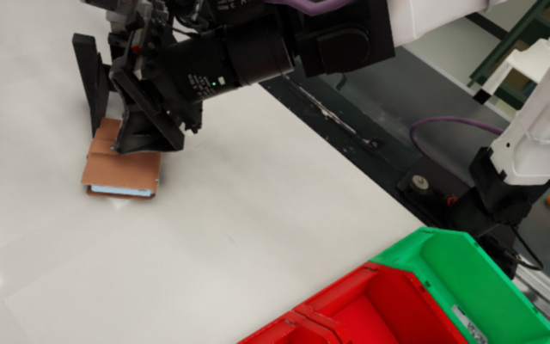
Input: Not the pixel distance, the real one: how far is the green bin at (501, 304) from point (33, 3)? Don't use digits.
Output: Eighty-one centimetres
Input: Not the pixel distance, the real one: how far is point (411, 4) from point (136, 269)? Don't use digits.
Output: Thirty-five centimetres
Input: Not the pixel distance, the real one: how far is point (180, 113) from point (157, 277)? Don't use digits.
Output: Seventeen centimetres
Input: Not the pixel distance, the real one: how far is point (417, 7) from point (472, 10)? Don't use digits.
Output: Five centimetres
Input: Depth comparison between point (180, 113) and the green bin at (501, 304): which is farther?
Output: The green bin at (501, 304)
